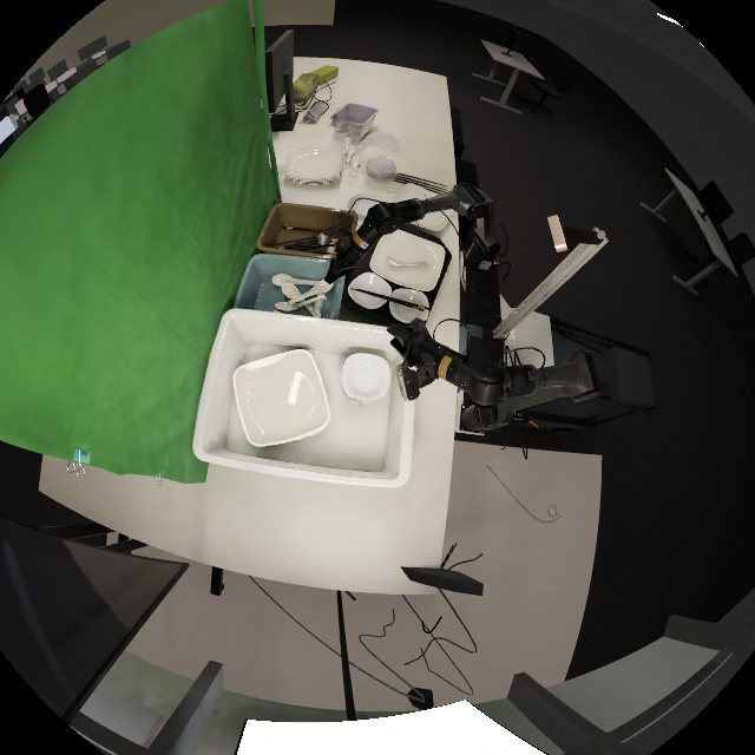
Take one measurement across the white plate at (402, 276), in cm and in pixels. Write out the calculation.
Actual size ≈ 24.2 cm
Opposite edges: (375, 248), (441, 272)
Size in the image = √((441 - 375)² + (272 - 248)²) = 70 px
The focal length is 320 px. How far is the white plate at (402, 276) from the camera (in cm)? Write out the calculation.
Distance = focal length · actual size / size in the image = 320 · 24.2 / 70 = 110.6 cm
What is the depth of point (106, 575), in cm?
36.5
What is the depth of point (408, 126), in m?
1.40
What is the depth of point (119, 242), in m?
0.33
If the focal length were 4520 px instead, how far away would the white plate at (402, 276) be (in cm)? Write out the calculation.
Distance = focal length · actual size / size in the image = 4520 · 24.2 / 70 = 1562.6 cm
